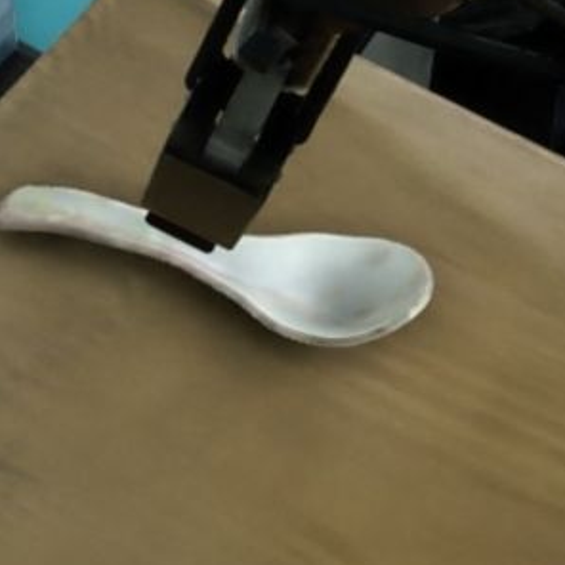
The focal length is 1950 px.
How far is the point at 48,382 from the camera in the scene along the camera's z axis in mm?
588

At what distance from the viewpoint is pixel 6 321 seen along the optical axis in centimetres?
60.0

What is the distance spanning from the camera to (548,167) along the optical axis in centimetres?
63.8

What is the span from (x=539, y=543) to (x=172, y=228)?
0.456 feet

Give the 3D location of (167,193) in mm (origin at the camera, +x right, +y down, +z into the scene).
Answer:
(-28, -22, 477)

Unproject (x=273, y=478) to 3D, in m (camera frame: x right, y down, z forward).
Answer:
(-0.002, 0.057, 0.571)

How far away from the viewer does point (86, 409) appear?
1.913 ft

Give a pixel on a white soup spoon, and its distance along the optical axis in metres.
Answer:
(331, 300), 0.603 metres

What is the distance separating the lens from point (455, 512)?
1.858 ft

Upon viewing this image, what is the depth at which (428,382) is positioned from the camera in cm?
59.1

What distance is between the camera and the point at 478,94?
1600 millimetres

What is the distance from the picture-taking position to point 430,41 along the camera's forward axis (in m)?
0.412
